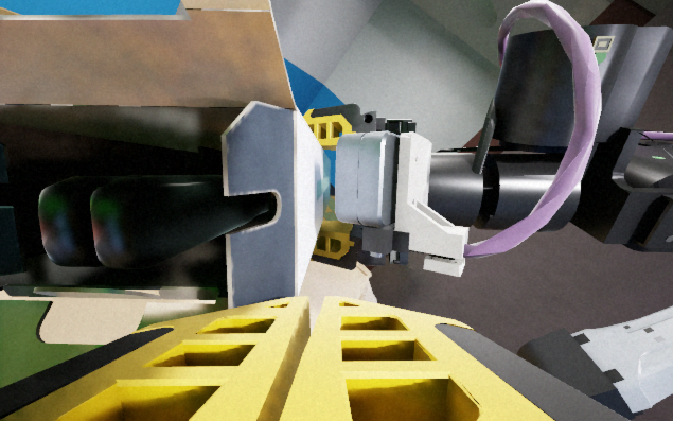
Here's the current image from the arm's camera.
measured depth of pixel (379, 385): 2.6cm.
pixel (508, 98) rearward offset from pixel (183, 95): 8.9cm.
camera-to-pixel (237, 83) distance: 6.3cm.
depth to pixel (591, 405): 2.1cm.
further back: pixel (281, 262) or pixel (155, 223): Pixel (155, 223).
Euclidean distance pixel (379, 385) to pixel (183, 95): 7.8cm.
